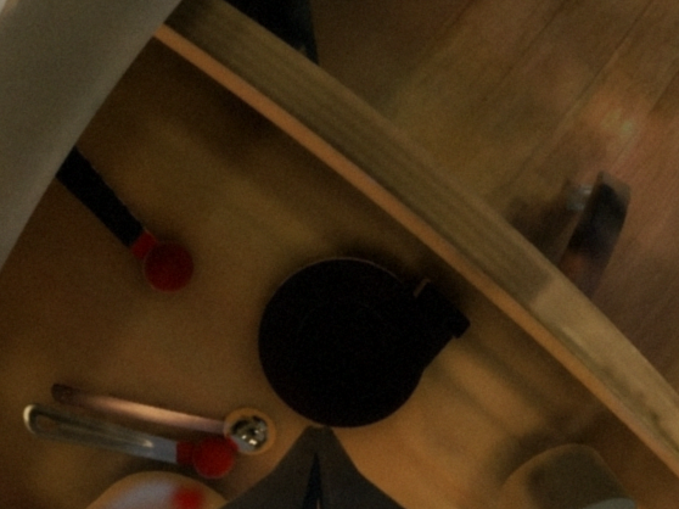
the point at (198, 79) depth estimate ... 192 mm
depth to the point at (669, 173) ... 946 mm
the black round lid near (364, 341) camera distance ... 192 mm
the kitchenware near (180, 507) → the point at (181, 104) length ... 154 mm
